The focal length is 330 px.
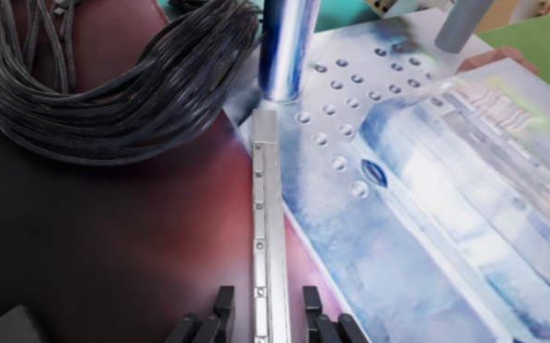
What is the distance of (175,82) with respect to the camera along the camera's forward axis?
0.625ft

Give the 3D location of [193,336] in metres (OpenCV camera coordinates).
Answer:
(-0.035, 0.070, 0.139)

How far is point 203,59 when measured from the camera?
199 mm

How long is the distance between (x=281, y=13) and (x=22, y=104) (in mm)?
174

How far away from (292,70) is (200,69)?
8.6 centimetres

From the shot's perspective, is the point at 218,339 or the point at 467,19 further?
the point at 467,19

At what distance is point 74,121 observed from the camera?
8.07 inches

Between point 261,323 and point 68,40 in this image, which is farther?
point 68,40

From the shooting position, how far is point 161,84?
0.615 ft

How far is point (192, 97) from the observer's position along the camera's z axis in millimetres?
197

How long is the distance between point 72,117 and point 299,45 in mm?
157

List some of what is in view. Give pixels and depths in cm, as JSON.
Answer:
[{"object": "black cables", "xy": [162, 58], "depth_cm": 17.9}, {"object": "grey bar", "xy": [266, 151], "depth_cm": 22.0}]

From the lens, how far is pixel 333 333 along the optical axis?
0.433 ft

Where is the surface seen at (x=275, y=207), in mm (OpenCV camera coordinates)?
(0, 22, 196)

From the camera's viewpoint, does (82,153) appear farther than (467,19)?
No

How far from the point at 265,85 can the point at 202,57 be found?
0.275ft

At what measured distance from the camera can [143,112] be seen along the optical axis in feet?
0.618

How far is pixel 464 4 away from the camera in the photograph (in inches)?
12.36
